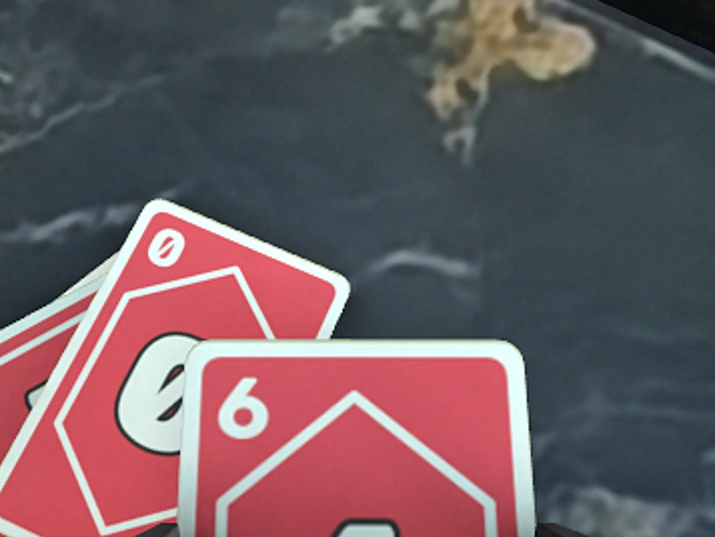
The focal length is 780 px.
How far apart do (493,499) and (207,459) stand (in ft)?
0.15

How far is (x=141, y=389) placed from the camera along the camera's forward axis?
17.9 centimetres

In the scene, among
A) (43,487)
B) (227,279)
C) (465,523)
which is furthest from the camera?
(227,279)

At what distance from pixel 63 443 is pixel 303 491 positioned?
3.09 inches

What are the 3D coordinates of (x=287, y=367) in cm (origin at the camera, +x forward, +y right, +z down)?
(12.7, -1.2, 1.6)

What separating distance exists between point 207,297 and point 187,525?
0.08 metres

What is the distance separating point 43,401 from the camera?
0.18 m

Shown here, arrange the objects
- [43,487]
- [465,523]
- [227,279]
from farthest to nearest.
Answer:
1. [227,279]
2. [43,487]
3. [465,523]

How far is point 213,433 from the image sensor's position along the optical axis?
0.12 meters

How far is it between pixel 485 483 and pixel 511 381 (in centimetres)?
1.7

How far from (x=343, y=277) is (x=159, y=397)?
0.05 m

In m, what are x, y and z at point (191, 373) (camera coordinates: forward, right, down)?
(0.126, -0.027, 0.017)

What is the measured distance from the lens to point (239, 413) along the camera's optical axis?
125mm

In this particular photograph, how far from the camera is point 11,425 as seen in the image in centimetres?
17.5

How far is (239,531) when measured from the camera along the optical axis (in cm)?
11.8

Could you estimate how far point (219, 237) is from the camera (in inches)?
7.62

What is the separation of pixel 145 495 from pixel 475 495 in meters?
0.08

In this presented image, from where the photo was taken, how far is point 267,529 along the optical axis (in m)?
0.12

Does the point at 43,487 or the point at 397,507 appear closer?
the point at 397,507

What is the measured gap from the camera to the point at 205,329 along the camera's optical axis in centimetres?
18.5

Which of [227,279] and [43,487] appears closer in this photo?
[43,487]

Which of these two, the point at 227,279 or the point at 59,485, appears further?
the point at 227,279

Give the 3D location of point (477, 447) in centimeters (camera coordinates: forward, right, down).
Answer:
(12.5, 1.9, 2.9)
